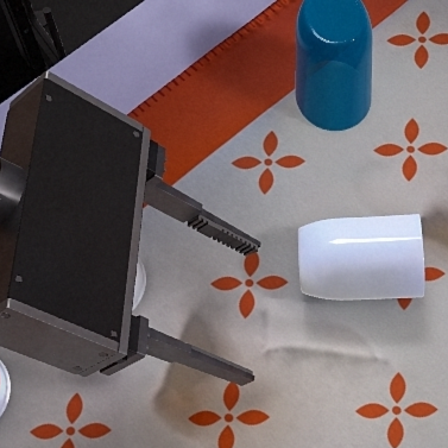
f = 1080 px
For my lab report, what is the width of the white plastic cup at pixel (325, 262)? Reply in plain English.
6 centimeters
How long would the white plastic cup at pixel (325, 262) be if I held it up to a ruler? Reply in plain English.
Approximately 9 centimeters.
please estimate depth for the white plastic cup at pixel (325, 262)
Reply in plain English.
79 centimeters or so.
